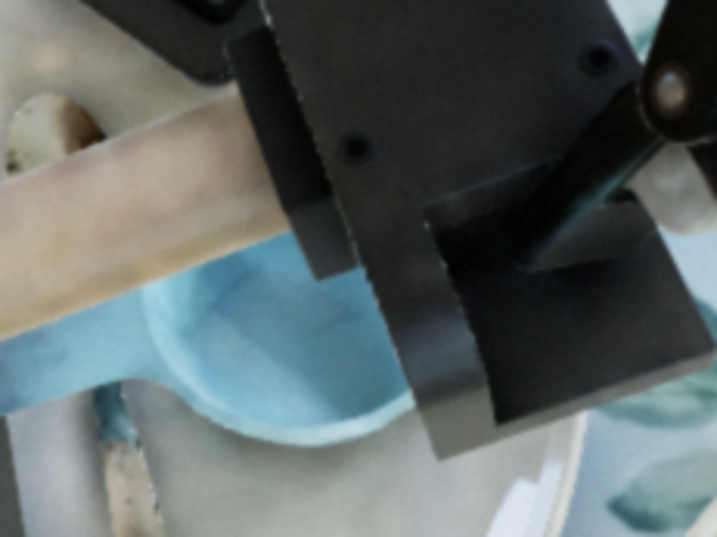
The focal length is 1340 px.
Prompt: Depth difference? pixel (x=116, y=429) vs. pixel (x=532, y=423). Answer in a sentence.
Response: Compared with pixel (x=532, y=423), pixel (x=116, y=429) is farther from the lens by 0.092 meters.

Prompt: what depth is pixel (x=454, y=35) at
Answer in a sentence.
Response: Measured from the camera, pixel (x=454, y=35) is 0.193 meters away.

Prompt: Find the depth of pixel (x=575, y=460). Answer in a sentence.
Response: The picture puts pixel (x=575, y=460) at a depth of 0.276 meters.

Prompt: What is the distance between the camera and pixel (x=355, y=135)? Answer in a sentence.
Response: The camera sees pixel (x=355, y=135) at a depth of 0.189 meters.

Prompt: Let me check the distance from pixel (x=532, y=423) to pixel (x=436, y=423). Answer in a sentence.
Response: Going straight from pixel (x=532, y=423) to pixel (x=436, y=423) covers 0.022 meters.

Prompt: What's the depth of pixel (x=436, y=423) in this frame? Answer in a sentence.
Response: The camera's distance to pixel (x=436, y=423) comes out to 0.195 meters.

